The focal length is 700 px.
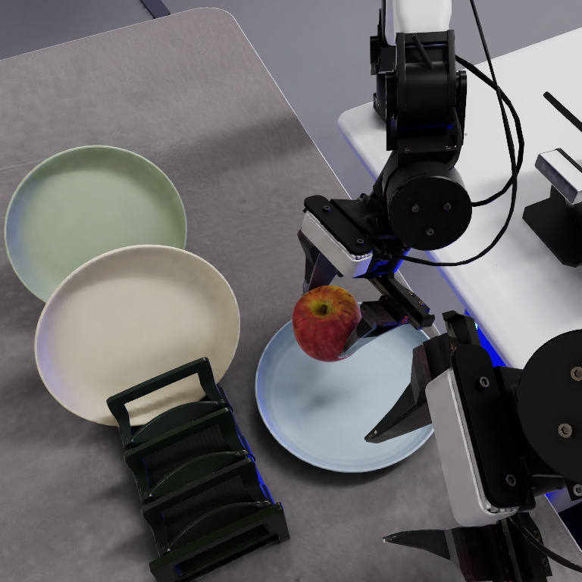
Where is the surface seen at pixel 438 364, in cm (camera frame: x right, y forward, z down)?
(8.5, 39.9, 4.2)

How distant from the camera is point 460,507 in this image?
0.30 meters

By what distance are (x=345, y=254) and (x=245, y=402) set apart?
0.832 ft

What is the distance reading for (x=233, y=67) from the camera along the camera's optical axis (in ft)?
3.58

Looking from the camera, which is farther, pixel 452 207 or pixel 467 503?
pixel 452 207

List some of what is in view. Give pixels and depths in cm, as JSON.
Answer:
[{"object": "red apple", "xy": [331, 326], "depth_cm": 64.4}, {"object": "black plate rack", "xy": [217, 514], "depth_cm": 63.8}]

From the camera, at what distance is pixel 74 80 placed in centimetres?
109.7

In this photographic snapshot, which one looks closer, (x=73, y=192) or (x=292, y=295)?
(x=73, y=192)

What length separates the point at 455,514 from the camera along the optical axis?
30.4 cm

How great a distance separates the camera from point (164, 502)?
0.59 m

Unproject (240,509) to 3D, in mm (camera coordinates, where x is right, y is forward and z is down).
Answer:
(-46, 640, 201)

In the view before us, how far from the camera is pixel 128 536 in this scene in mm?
656

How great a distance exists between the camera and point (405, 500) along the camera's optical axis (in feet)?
2.16

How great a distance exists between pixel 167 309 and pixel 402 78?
1.040 feet

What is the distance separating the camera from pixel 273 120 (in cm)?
100.8

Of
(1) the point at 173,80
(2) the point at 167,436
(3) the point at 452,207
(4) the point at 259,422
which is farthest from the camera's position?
(1) the point at 173,80

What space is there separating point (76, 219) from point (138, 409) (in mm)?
222

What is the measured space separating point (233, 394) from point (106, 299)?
0.17m
